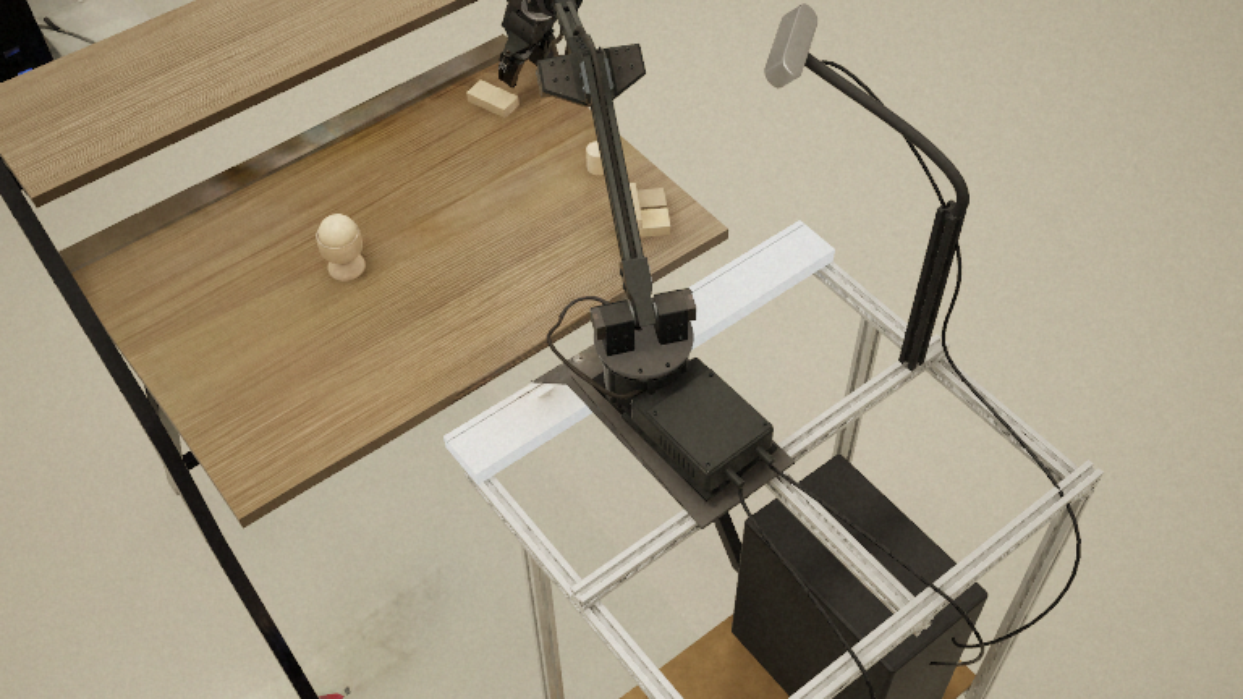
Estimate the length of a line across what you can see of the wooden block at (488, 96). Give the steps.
True span ≈ 6.3 cm
Opposite edges: (470, 89), (514, 108)
Apparent span = sqrt((514 - 470)^2 + (108 - 89)^2) = 48 px
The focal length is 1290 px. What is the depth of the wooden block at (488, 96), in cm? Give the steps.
Depth = focal length * true span / apparent span = 1290 * 6.3 / 48 = 169.3 cm
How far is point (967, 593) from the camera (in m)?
1.475
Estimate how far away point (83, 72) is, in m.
1.479
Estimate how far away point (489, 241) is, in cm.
148.8
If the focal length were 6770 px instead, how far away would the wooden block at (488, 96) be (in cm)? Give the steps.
Depth = focal length * true span / apparent span = 6770 * 6.3 / 48 = 888.6 cm
